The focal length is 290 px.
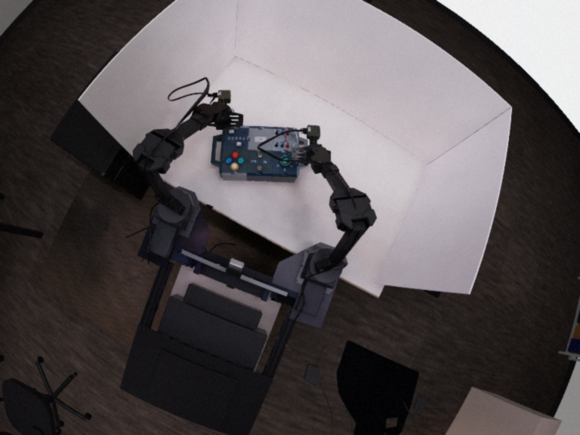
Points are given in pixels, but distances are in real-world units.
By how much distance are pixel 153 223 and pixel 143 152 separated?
0.469 meters

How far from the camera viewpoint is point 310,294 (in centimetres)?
101.6

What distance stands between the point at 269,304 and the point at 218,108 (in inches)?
31.84

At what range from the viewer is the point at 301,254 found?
1.077 meters

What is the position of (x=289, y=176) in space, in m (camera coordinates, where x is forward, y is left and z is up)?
(1.139, 0.002, 0.164)

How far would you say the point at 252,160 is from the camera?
113.0 centimetres

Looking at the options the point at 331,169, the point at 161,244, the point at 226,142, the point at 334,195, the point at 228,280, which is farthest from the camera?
the point at 226,142

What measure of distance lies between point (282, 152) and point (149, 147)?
61.4cm

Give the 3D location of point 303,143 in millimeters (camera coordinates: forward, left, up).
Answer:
(1187, -59, 311)

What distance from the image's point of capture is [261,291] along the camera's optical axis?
41.88 inches

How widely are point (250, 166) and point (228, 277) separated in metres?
0.442

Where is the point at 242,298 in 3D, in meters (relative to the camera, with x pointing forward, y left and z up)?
(1.180, 0.204, -0.345)

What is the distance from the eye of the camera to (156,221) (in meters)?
1.016

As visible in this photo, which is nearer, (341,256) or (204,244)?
(341,256)

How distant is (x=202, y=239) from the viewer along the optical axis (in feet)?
3.391

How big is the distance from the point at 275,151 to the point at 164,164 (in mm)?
594

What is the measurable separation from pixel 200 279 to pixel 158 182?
23.11 inches

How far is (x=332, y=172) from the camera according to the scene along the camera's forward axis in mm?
832

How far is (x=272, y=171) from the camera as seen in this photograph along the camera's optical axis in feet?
3.719

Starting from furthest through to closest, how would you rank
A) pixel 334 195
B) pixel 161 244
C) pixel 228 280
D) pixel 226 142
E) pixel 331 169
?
pixel 226 142
pixel 228 280
pixel 161 244
pixel 331 169
pixel 334 195

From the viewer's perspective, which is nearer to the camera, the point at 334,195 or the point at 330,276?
the point at 334,195

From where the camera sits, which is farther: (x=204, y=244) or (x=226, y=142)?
(x=226, y=142)

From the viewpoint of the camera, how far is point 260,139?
115.0 centimetres
